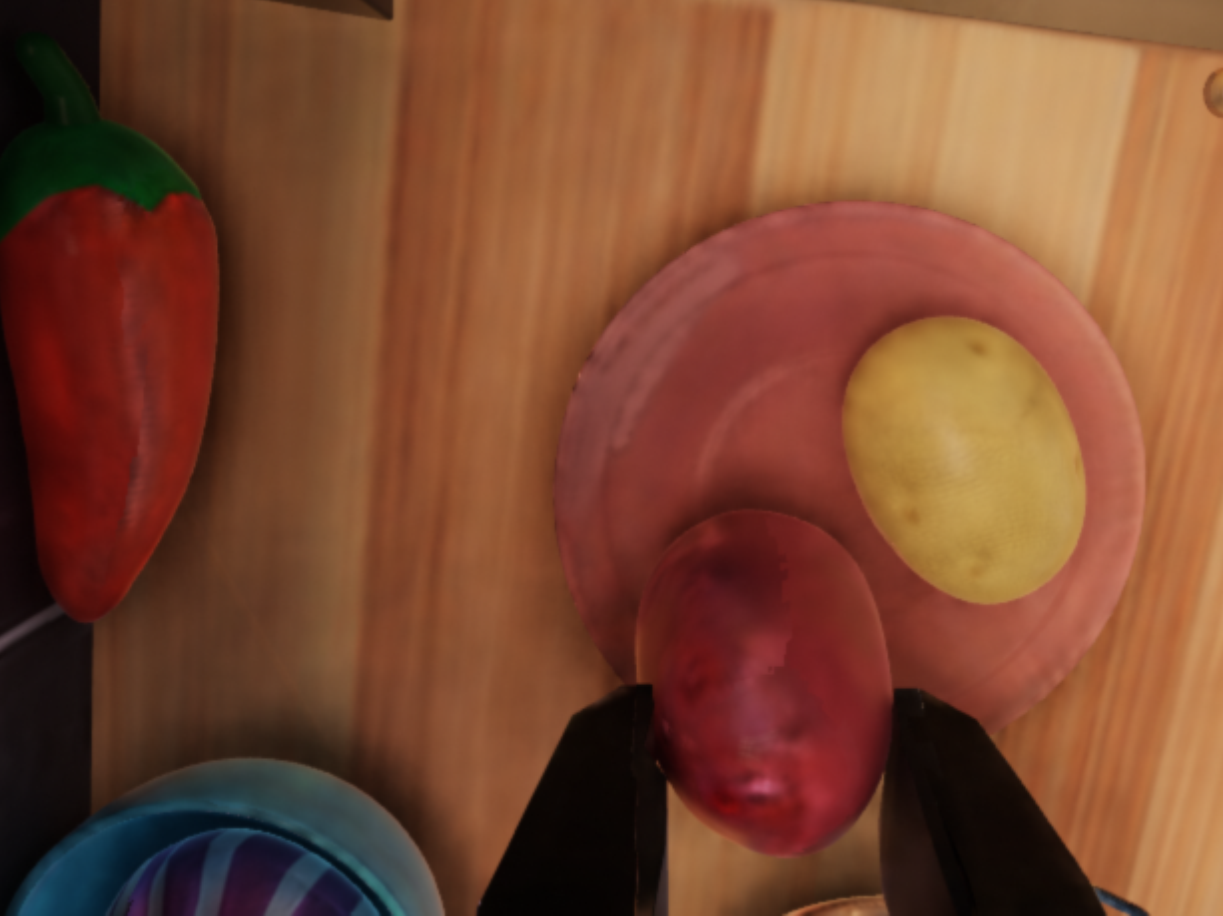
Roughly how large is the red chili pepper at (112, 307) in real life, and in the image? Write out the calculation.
Actual span: about 7.4 cm
Edge pixels: (75, 68), (151, 553)
Span in pixels = sqrt((151 - 75)^2 + (553 - 68)^2) = 491 px
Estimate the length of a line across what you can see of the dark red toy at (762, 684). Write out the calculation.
Actual span: about 3.0 cm
Edge pixels: (652, 684), (891, 684)
Span in pixels = 891 - 652 = 239 px
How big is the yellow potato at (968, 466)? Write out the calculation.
Actual span: about 4.4 cm
Edge pixels: (911, 323), (1020, 596)
Span in pixels = sqrt((1020 - 911)^2 + (596 - 323)^2) = 294 px
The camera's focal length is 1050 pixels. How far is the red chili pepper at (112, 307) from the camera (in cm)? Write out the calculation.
Distance = focal length * actual span / span in pixels = 1050 * 7.4 / 491 = 15.8 cm
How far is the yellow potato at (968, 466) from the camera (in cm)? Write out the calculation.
Distance = focal length * actual span / span in pixels = 1050 * 4.4 / 294 = 15.7 cm
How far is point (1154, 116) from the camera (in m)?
0.17
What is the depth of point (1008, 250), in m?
0.16
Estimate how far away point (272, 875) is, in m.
0.17
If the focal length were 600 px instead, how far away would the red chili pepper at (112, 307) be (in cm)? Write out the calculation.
Distance = focal length * actual span / span in pixels = 600 * 7.4 / 491 = 9.0 cm
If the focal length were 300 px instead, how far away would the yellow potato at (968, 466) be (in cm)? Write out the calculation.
Distance = focal length * actual span / span in pixels = 300 * 4.4 / 294 = 4.5 cm
